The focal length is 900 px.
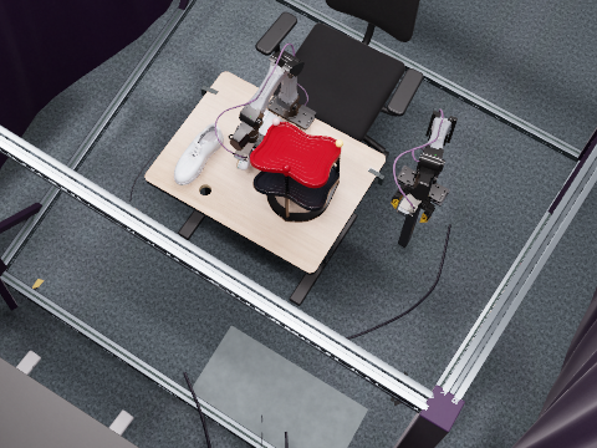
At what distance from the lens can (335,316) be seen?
399.3 cm

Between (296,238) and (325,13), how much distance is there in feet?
5.340

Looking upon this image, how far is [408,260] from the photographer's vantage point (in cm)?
410.4

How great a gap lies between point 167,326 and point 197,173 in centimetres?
78.6

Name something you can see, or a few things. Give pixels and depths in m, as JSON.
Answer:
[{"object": "white sneaker", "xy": [182, 177], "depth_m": 3.529}]

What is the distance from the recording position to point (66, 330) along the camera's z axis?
3.950 metres

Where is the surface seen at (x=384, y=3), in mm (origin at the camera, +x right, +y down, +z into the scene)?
(371, -947, 3842)

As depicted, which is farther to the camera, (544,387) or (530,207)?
(530,207)

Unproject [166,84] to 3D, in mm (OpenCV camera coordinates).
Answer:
(-656, -693, 4455)

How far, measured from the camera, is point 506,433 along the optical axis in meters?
3.799

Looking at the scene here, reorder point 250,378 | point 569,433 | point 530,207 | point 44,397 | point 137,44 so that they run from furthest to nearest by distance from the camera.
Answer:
point 137,44 > point 530,207 > point 250,378 > point 44,397 > point 569,433

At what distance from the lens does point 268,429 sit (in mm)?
3790

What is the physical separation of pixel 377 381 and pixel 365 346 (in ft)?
7.032

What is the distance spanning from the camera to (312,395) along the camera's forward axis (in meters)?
3.852

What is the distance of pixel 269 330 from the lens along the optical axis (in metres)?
3.964

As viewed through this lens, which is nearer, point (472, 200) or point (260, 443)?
point (260, 443)

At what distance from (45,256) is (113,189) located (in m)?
0.440

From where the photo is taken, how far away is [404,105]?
3723 millimetres
